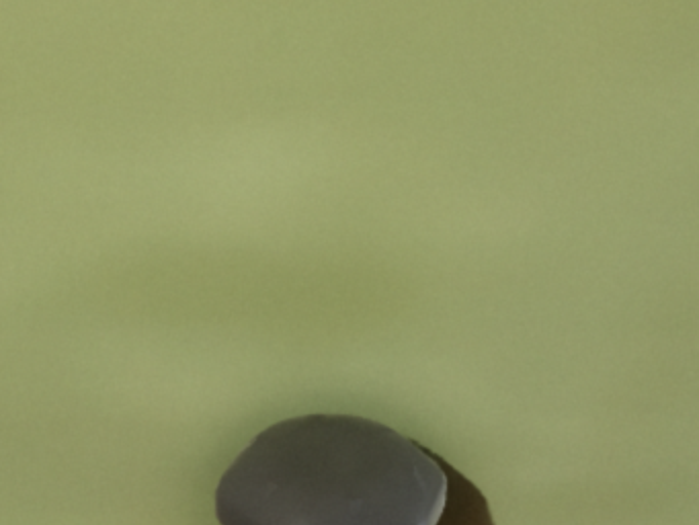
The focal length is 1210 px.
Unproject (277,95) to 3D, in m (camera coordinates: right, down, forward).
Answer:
(-0.005, -0.012, 0.088)

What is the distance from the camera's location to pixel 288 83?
0.289 feet

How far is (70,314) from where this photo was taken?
0.094 metres

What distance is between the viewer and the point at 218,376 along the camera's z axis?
97 millimetres

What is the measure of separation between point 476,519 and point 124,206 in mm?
39

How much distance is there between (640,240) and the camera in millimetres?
93

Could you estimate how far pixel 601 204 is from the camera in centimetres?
9.2

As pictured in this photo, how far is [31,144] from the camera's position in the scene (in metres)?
0.089

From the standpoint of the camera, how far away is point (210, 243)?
92mm

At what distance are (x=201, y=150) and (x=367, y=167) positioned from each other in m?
0.012

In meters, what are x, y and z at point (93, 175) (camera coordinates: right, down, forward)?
(-0.019, -0.007, 0.090)

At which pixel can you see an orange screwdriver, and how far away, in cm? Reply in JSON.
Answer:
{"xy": [288, 511], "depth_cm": 8.3}

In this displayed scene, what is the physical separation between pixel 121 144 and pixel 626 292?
40mm

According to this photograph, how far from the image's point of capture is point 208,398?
0.319 ft
